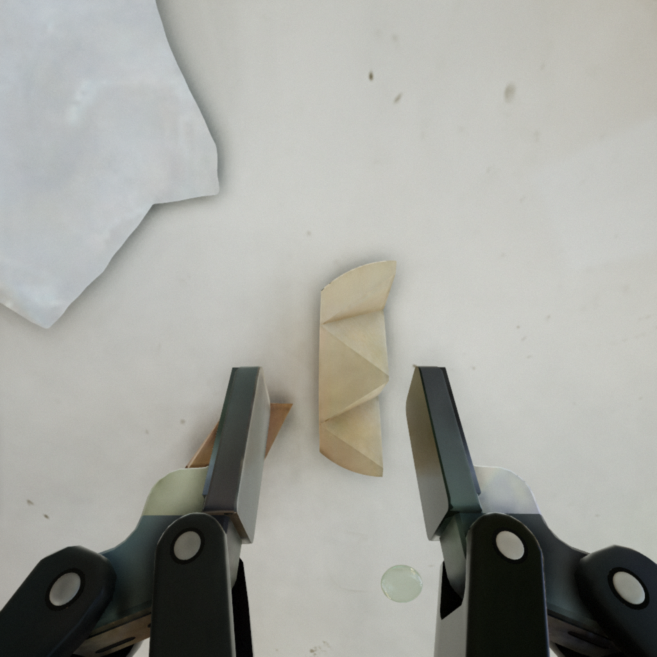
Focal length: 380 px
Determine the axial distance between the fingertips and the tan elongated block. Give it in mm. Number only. 19
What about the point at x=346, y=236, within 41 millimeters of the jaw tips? No.
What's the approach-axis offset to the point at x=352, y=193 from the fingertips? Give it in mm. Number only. 57
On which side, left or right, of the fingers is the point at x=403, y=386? right
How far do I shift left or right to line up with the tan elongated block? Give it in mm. right 3
